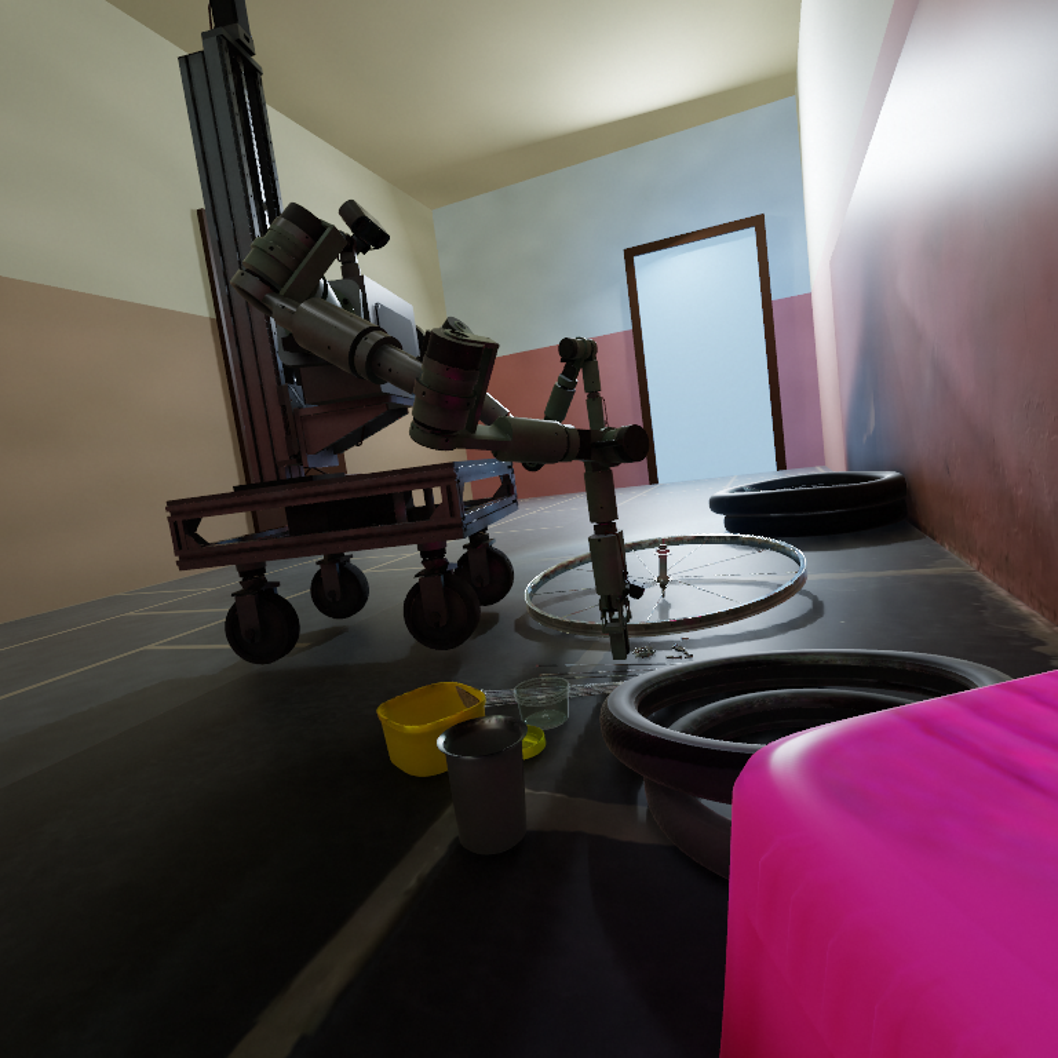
depth check: the clear plastic cup vs the spoked bicycle wheel at column 722, row 620, which is farther
Of the clear plastic cup and the spoked bicycle wheel at column 722, row 620, the one sitting further away is the spoked bicycle wheel.

depth check: the large black tyre at column 649, row 745 vs the black tyre at column 875, row 484, which is farther
Of the large black tyre at column 649, row 745 and the black tyre at column 875, row 484, the one sitting further away is the black tyre.

How far do you reckon the large black tyre at column 649, row 745 is from the clear plastic cup at column 536, row 700? Report lengths in inches.
The estimated distance from the clear plastic cup at column 536, row 700 to the large black tyre at column 649, row 745 is 10.6 in.

